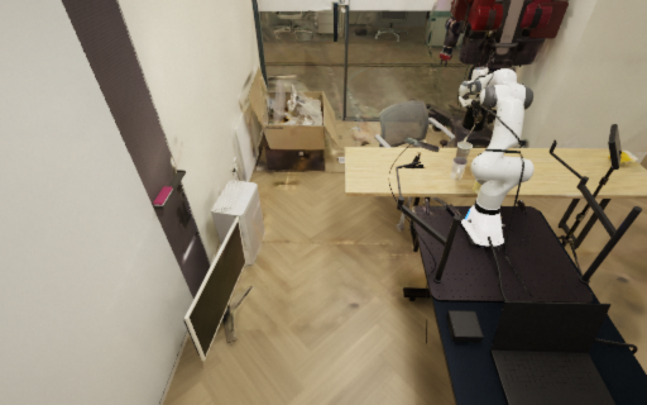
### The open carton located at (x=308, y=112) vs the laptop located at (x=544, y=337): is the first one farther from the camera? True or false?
True

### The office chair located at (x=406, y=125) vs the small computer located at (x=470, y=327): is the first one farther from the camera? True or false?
True

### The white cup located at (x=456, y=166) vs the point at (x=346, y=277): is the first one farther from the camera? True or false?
False

